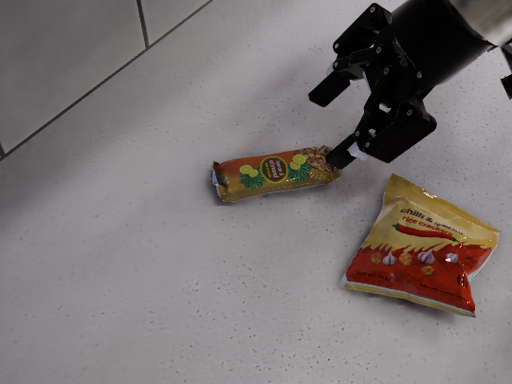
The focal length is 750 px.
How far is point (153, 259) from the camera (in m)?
0.693
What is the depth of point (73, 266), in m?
0.686
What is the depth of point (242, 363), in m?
0.638
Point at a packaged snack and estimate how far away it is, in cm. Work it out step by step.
Location: (252, 179)
Endpoints: (273, 153), (279, 191)
Size in pixels = sqrt((279 - 273)^2 + (191 - 153)^2) = 38 px
Physical size ≈ 3.8 cm
Distance from the camera = focal length * physical size / size in pixels = 750 * 3.8 / 38 = 75.0 cm
